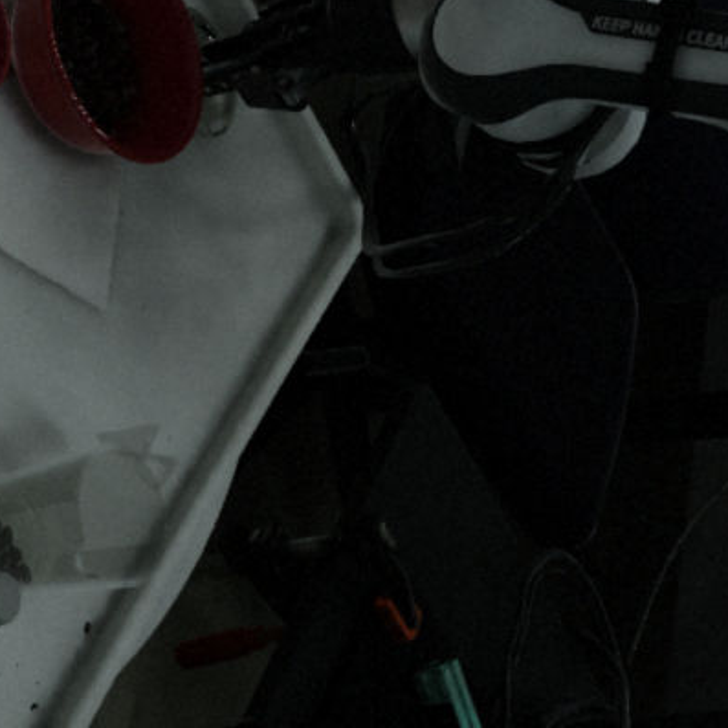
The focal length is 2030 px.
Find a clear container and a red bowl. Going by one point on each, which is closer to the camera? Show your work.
Clear container: pixel (28, 532), depth ≈ 113.5 cm
Red bowl: pixel (138, 2), depth ≈ 137.7 cm
Comparison: 113.5 < 137.7
Closer to the camera: clear container
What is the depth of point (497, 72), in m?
1.19
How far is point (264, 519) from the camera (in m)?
2.70
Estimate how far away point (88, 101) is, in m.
1.33
